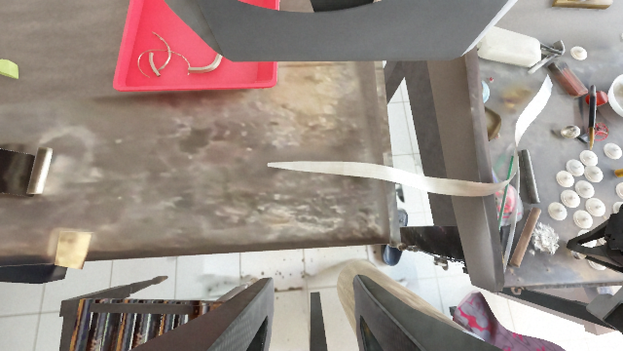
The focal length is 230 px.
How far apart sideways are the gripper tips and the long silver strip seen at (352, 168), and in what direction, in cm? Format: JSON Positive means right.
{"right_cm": 5.8}

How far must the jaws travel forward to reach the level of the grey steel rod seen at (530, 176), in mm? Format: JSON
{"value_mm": 283}

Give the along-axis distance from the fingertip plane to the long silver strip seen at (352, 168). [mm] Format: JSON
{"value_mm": 246}

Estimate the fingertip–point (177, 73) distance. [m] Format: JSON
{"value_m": 0.446}

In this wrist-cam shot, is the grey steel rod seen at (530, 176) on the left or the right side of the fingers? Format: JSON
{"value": "right"}

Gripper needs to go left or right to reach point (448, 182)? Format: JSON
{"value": "right"}

